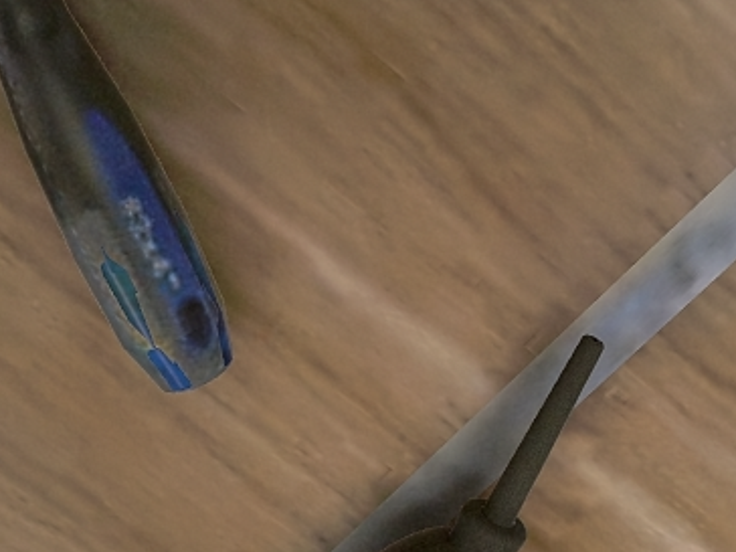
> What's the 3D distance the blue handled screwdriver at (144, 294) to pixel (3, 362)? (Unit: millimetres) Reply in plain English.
About 61 mm.
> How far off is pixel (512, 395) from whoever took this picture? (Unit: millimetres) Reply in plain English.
I'd say 342 mm.
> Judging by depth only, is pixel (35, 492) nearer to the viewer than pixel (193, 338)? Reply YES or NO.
NO
